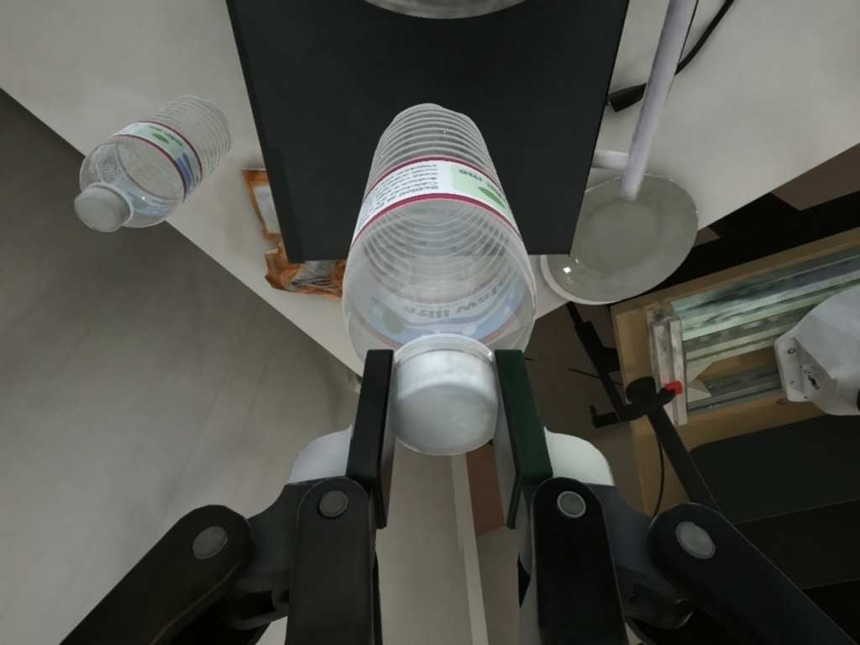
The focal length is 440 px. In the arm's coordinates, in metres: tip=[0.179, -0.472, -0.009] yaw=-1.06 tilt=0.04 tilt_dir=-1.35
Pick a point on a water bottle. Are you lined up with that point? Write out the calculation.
Water bottle: pixel (149, 164)
Spot straight below the gripper: (441, 341)
Offset right in the picture ≈ -0.193 m
Offset up in the picture ≈ -0.027 m (measured parallel to the ground, though from here the point appears above the landing spot)
Picture right, in the arm's axes = (cos(yaw), sin(yaw)) = (cos(-1.06), sin(-1.06)) = (0.489, -0.872)
Picture up, in the arm's axes = (-sin(yaw), cos(yaw)) = (0.872, 0.489)
Move = offset right × picture right + offset up × picture up = -0.193 × (0.489, -0.872) + (-0.027) × (0.872, 0.489) = (-0.118, 0.155) m
Goal = tip + move = (0.179, -0.472) + (-0.118, 0.155) = (0.061, -0.317) m
Distance to move = √((-0.118)² + 0.155²) = 0.195 m
Lined up (within 0.02 m)? 0.195 ≥ 0.02, so no
